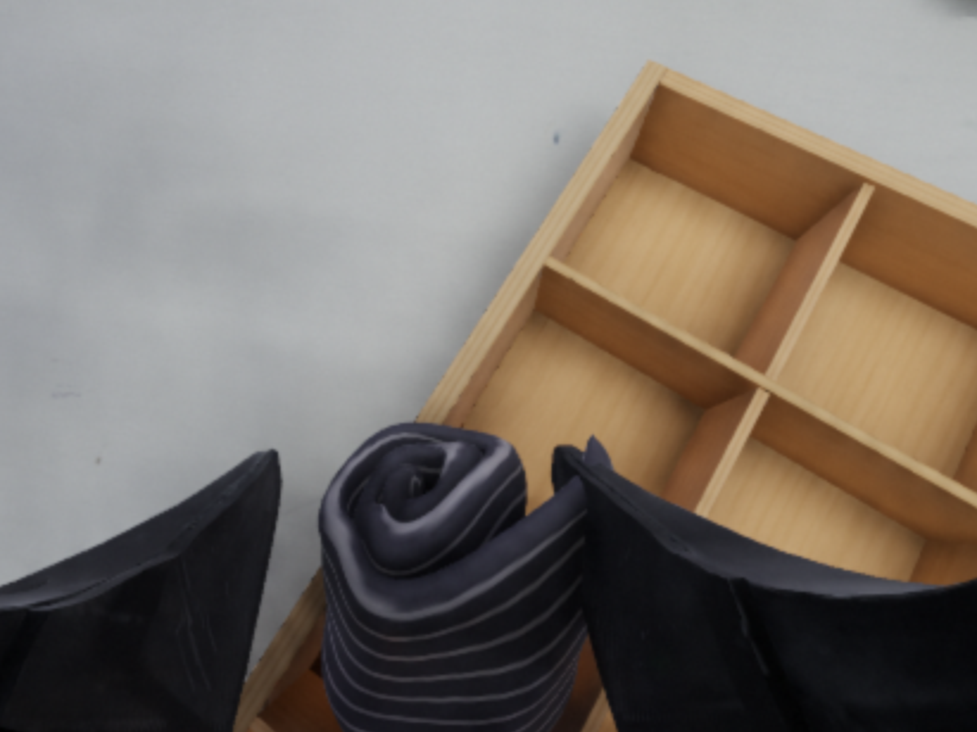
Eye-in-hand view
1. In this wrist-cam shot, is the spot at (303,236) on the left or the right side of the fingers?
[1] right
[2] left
[2] left
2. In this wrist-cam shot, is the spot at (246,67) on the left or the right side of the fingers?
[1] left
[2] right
[1] left
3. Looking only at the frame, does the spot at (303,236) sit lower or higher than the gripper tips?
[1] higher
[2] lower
[1] higher
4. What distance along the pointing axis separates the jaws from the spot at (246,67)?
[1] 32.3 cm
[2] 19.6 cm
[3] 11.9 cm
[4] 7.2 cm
[2] 19.6 cm
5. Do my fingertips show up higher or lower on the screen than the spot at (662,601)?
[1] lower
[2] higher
[2] higher
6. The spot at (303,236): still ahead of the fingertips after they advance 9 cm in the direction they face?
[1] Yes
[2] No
[1] Yes
